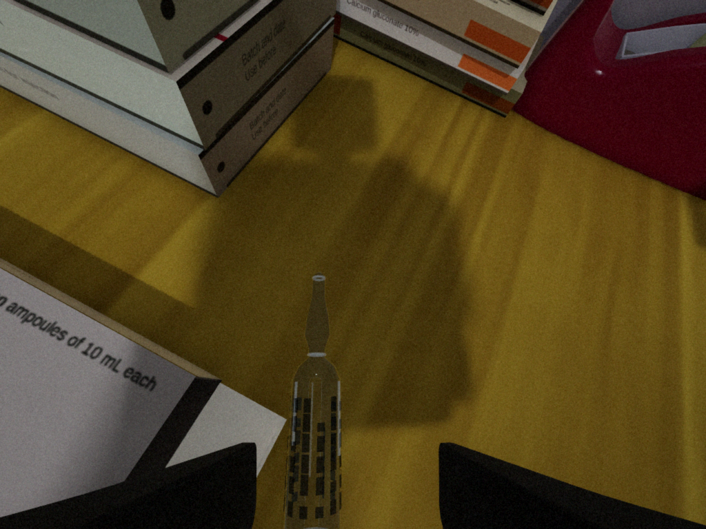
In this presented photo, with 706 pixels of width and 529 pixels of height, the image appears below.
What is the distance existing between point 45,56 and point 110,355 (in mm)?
108

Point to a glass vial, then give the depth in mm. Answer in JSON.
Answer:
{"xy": [317, 405], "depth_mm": 92}

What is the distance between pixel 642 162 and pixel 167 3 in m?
0.237

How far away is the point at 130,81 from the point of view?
94 mm

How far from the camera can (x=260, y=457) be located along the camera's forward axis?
0.096 meters

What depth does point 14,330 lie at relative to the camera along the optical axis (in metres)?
0.078

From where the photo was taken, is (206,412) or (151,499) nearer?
(151,499)

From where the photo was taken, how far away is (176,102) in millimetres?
93

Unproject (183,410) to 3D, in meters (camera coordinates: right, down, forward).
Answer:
(-0.056, 0.048, 0.099)

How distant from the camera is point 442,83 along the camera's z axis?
0.598 feet

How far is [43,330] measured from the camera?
0.260ft

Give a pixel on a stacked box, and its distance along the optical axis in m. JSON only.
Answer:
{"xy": [125, 80], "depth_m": 0.095}

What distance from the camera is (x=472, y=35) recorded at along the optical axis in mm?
144

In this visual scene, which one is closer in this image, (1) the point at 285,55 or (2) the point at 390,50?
(1) the point at 285,55

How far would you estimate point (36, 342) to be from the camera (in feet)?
0.256

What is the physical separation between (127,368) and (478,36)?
7.59 inches

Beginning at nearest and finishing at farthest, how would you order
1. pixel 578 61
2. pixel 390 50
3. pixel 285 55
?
pixel 285 55, pixel 578 61, pixel 390 50

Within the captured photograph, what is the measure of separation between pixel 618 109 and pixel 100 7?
224mm

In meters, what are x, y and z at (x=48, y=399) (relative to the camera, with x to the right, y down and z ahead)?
(-0.075, 0.033, 0.073)
